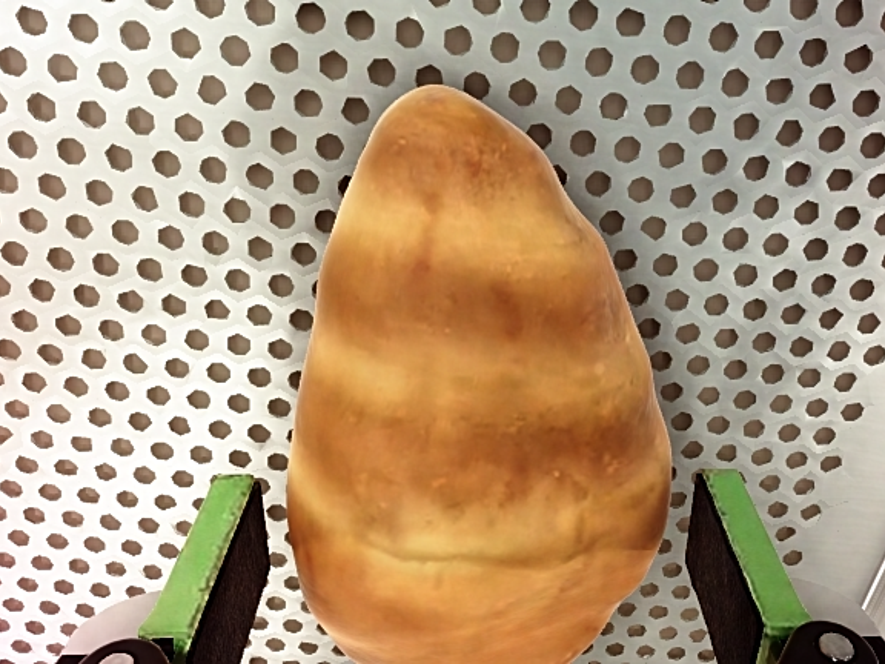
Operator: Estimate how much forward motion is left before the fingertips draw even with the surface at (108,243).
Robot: 1 cm.
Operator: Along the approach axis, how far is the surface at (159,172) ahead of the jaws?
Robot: 1 cm.
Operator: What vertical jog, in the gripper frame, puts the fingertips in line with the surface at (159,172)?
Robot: Up: 6 cm.
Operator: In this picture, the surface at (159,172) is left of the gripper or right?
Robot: Left.
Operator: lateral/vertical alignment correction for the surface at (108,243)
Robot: Left: 7 cm / up: 5 cm.
